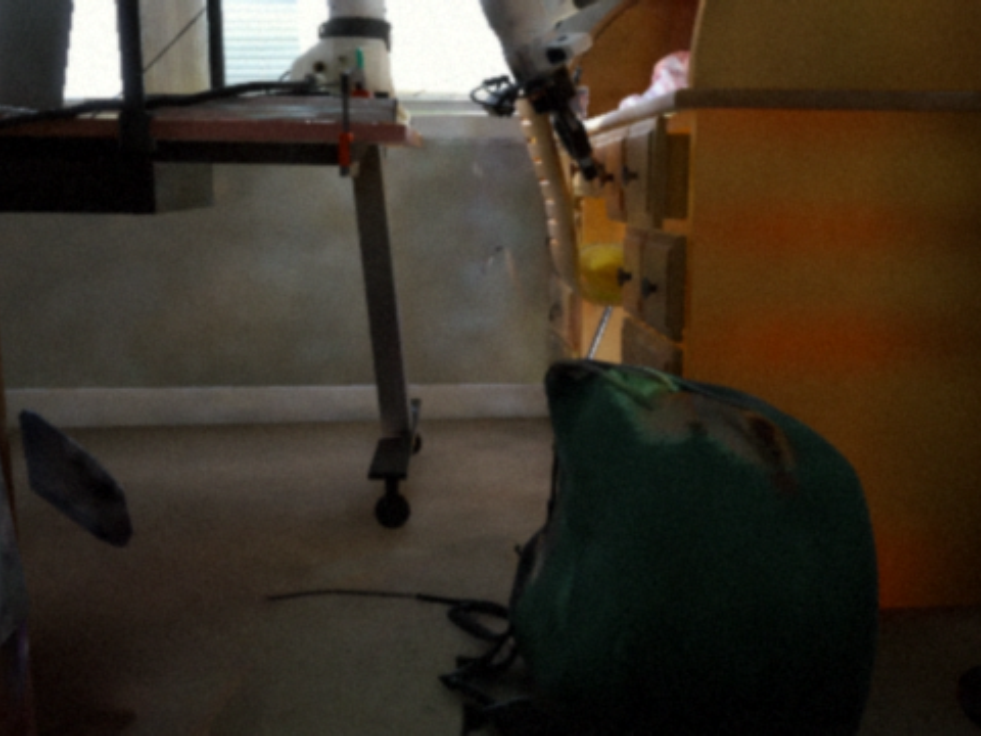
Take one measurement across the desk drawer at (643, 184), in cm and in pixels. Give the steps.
Real size: about 14.2 cm
Endpoints: (642, 226), (646, 121)
Apparent size = sqrt((646 - 642)^2 + (226 - 121)^2) = 105 px
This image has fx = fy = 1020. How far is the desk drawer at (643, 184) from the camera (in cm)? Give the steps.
Distance from the camera = focal length * real size / apparent size = 1020 * 14.2 / 105 = 137.9 cm
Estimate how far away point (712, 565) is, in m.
0.998
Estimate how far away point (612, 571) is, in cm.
106.6
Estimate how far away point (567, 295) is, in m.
2.286
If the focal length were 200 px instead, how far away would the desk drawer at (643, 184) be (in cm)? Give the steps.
Distance from the camera = focal length * real size / apparent size = 200 * 14.2 / 105 = 27.0 cm
